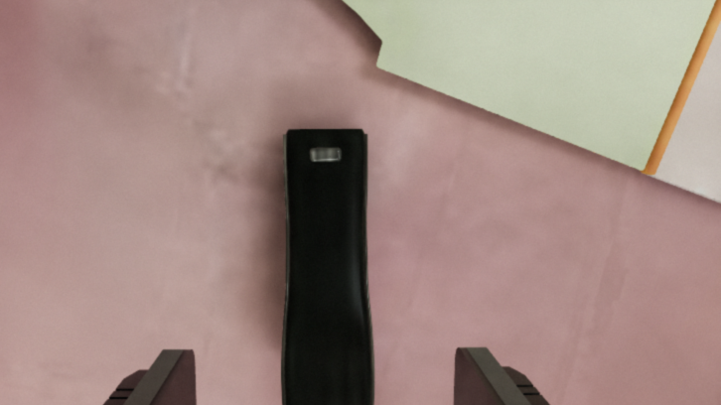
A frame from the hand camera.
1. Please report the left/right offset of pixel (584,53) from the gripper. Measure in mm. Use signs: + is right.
+100
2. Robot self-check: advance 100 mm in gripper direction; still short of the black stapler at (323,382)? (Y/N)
N
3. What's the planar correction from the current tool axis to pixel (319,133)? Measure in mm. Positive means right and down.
-1, -61
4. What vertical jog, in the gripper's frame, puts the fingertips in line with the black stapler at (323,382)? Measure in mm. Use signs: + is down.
+21
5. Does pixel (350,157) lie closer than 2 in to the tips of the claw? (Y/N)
N
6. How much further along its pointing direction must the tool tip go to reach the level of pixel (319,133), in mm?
69
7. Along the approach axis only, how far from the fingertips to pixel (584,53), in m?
0.093
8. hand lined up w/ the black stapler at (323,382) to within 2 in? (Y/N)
Y
